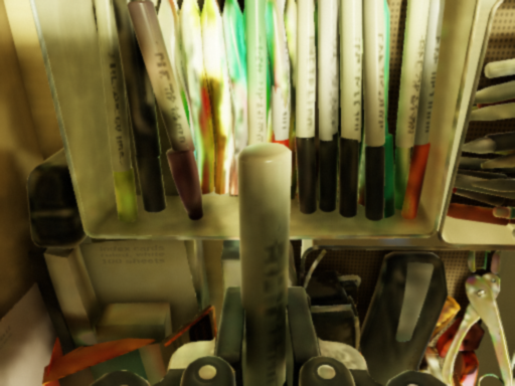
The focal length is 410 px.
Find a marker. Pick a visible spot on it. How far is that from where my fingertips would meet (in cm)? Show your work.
Where the fingertips would meet: pixel (264, 311), depth ≈ 14.1 cm
Marker: pixel (418, 6), depth ≈ 21.3 cm
Forward = object depth - fingertip depth = 21.3 - 14.1 = 7.2 cm
Right of the fingertips ≈ 8.1 cm
Down from the fingertips ≈ -13.7 cm
Straight-line distance = √(forward² + right² + down²) = √(7.2² + 8.1² + (-13.7)²) = 17.5 cm
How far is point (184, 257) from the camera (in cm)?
30.6
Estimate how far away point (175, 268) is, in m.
0.310
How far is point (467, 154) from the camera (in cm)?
28.4
